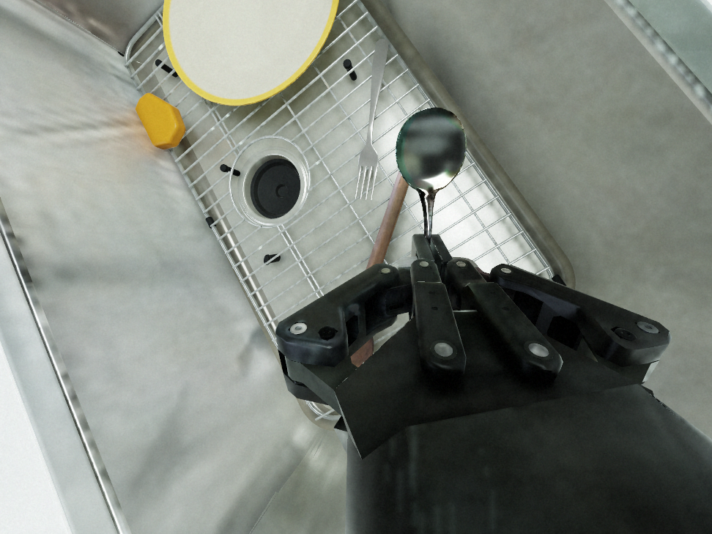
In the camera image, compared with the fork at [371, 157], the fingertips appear lower.
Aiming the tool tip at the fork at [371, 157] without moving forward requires 3.5 cm to the left and 2.9 cm up.
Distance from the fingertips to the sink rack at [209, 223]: 36.4 cm.
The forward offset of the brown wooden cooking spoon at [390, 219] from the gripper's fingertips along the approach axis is 16.2 cm.
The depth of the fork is 34.4 cm.
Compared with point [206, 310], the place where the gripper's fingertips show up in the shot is higher.
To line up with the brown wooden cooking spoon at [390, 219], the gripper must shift left.
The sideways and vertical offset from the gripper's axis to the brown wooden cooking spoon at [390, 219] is 1.1 cm to the left and 3.7 cm down.
